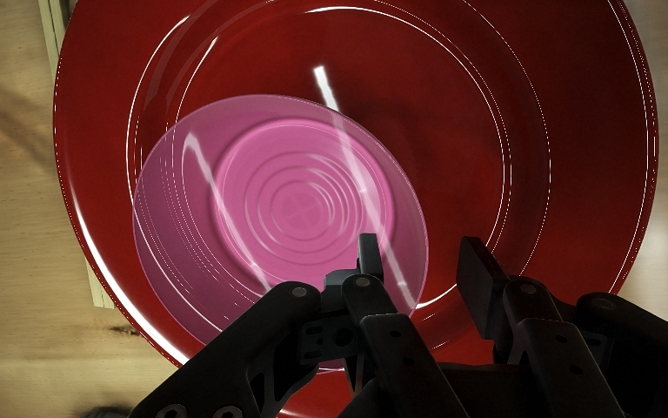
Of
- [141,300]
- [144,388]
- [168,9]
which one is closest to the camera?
[168,9]

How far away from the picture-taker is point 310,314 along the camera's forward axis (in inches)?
4.37

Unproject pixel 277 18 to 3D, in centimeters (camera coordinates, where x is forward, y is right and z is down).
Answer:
(18.1, -2.5, -8.2)

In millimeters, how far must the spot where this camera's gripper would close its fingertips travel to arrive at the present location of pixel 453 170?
47

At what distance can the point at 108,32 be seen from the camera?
17.8cm

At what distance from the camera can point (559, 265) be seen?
0.583ft

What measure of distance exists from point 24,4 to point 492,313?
0.250m

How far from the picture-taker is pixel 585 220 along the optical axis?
16.9 centimetres

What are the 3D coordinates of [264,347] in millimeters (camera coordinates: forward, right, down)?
(95, -16, 31)

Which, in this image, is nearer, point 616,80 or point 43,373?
point 616,80

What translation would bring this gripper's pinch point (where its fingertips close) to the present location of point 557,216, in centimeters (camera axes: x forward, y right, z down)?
(0.6, 5.9, -1.6)

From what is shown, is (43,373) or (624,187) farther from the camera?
(43,373)

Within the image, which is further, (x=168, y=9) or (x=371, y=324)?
(x=168, y=9)

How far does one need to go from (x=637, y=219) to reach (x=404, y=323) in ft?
0.399

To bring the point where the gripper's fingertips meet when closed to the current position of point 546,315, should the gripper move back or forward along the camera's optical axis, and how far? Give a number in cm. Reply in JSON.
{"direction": "back", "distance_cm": 6.0}

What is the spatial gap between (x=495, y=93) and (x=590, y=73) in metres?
0.034

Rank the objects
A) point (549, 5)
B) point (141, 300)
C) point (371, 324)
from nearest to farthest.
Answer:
1. point (371, 324)
2. point (549, 5)
3. point (141, 300)

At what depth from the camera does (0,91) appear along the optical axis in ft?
0.726

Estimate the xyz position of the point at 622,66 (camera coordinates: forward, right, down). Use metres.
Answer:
(0.146, 0.100, -0.050)

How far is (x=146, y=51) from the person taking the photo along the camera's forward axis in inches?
7.17

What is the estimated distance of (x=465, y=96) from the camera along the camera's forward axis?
17.7 centimetres

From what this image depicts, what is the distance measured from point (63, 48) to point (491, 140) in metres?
0.189

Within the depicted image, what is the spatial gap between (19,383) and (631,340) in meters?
0.364

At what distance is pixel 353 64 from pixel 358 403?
141 millimetres

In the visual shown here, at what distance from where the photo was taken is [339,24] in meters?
0.177

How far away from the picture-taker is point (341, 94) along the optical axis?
7.28 inches

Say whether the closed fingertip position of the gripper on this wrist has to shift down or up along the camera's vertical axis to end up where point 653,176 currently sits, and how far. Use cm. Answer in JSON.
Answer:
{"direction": "up", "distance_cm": 3.1}
